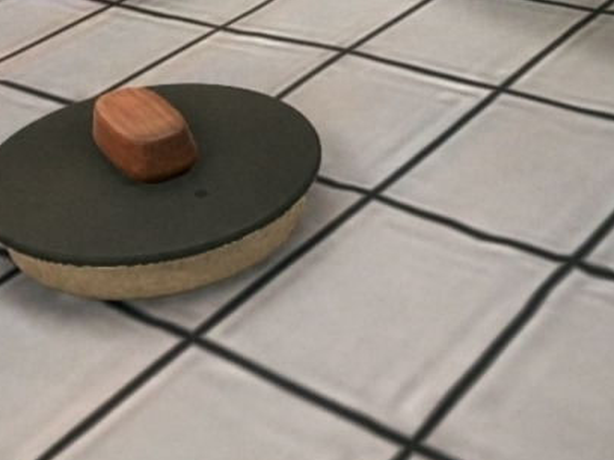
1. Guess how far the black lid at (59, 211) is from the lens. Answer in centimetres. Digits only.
17.0
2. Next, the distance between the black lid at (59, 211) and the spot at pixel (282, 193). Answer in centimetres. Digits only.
3.6
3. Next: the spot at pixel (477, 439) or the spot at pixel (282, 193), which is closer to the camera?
spot at pixel (477, 439)
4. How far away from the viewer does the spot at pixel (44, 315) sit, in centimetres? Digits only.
16.8
